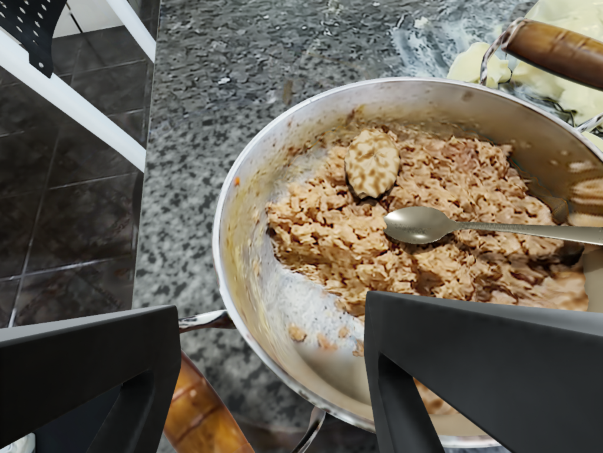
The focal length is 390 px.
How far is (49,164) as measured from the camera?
1342 mm

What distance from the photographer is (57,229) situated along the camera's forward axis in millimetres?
1185

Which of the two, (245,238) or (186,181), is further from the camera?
(186,181)

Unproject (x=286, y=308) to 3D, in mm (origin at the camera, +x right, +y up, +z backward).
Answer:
(-9, -50, -238)

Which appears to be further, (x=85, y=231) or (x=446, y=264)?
(x=85, y=231)

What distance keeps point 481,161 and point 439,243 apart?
58 mm

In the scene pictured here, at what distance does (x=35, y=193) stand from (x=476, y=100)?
1.43 meters

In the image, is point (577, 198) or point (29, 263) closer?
point (577, 198)

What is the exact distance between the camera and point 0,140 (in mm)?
1433

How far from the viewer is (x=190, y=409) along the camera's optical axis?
0.12m

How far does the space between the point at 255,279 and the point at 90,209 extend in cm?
119.2

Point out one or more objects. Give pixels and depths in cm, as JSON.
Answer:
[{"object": "metal spoon", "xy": [402, 221], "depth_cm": 21.0}, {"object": "metal pot", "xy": [257, 304], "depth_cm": 19.7}]

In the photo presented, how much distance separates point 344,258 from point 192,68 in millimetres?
278

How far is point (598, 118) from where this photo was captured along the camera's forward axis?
7.59 inches

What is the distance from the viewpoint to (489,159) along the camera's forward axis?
223mm

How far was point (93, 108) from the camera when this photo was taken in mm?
516

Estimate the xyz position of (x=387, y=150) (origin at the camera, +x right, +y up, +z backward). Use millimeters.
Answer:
(48, 43, -217)

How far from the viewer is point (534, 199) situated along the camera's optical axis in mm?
210
